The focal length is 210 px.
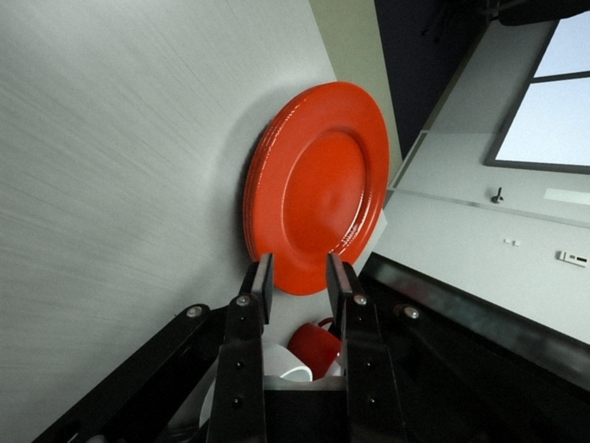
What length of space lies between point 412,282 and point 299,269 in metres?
0.326

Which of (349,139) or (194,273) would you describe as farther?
(349,139)

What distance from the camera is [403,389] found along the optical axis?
1.236 feet

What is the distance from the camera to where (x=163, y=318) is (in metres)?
0.189

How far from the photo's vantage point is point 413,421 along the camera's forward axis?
0.350 meters

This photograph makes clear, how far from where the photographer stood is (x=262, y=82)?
0.615ft

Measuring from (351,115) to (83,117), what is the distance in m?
0.231

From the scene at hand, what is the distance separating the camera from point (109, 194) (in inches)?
5.46

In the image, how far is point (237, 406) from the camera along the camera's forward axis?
0.166 feet

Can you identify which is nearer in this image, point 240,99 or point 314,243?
point 240,99

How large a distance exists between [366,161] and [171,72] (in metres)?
0.251

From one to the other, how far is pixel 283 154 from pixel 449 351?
0.169 metres

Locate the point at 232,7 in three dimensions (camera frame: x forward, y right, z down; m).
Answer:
(0.156, -0.047, -0.160)

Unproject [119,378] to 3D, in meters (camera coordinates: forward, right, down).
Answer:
(0.060, -0.051, 0.046)

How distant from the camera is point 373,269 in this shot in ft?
1.673

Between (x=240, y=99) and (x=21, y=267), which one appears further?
(x=240, y=99)

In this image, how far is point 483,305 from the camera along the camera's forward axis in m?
0.381

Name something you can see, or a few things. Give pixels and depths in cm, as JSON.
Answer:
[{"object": "red plate", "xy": [301, 183], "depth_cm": 23.3}]
